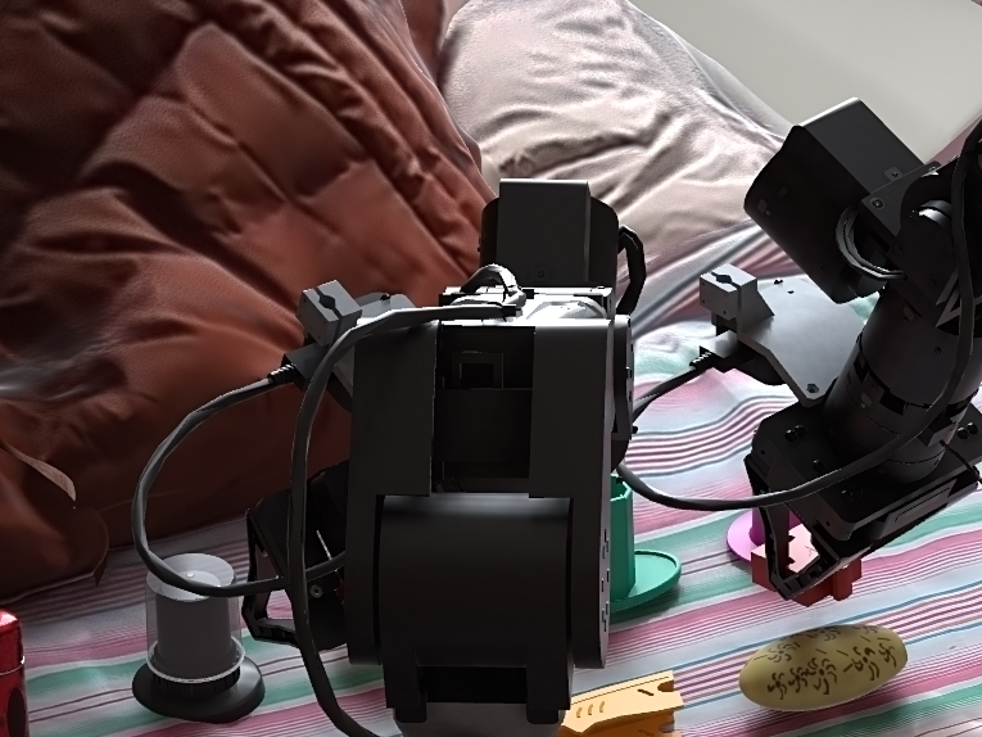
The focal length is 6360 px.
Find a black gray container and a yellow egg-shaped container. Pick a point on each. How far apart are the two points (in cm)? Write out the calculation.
Black gray container: pixel (194, 629), depth ≈ 285.0 cm
Yellow egg-shaped container: pixel (811, 678), depth ≈ 286.3 cm
Difference across the image ≈ 27.7 cm
Depth difference = 286.3 − 285.0 = 1.3 cm
Total distance = √(difference across the image² + depth difference²) = √(27.7² + 1.3²) = 27.7 cm
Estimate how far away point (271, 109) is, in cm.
314.1
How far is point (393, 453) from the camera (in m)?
2.251
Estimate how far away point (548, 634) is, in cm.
224.3
